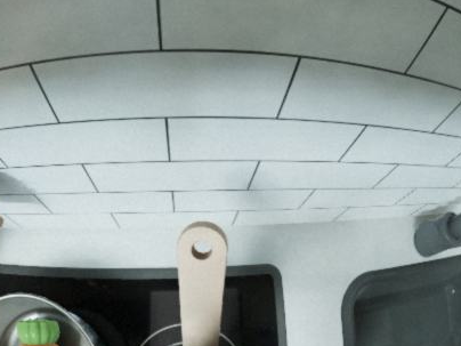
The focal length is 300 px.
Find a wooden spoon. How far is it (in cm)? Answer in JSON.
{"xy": [193, 273], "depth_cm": 11.5}
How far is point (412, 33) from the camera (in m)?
0.078
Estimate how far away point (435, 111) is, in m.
0.115
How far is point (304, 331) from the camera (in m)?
0.225
